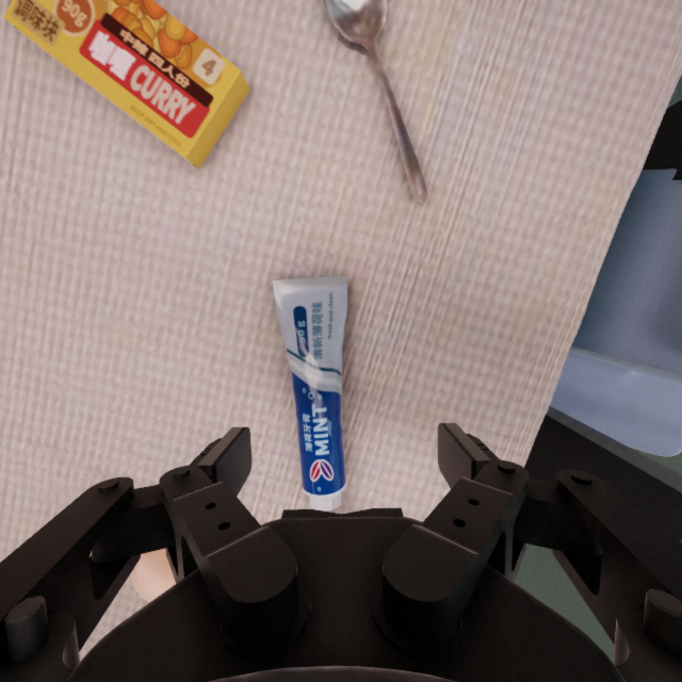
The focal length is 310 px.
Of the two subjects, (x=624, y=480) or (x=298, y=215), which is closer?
(x=298, y=215)

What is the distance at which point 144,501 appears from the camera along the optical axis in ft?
0.30

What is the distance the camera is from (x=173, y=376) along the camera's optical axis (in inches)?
10.24

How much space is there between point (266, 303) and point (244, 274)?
1.12 inches

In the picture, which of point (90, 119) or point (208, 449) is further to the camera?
point (90, 119)

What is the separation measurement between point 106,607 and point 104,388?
23.3 cm

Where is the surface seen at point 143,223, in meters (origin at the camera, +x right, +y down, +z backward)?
(-0.155, -0.093, -0.244)

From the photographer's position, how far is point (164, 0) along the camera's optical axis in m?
0.22

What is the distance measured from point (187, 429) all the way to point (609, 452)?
45.7 cm

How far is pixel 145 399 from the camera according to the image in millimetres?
263

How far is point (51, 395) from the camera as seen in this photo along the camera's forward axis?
0.868 ft

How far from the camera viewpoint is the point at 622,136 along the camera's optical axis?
0.750 feet

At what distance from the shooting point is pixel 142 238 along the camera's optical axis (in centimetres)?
24.6

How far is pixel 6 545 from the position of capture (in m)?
0.28

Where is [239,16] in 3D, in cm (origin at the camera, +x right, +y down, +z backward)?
(-7.3, -23.4, -22.4)

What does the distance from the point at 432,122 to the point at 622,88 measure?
138mm

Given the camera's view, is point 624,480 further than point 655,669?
Yes
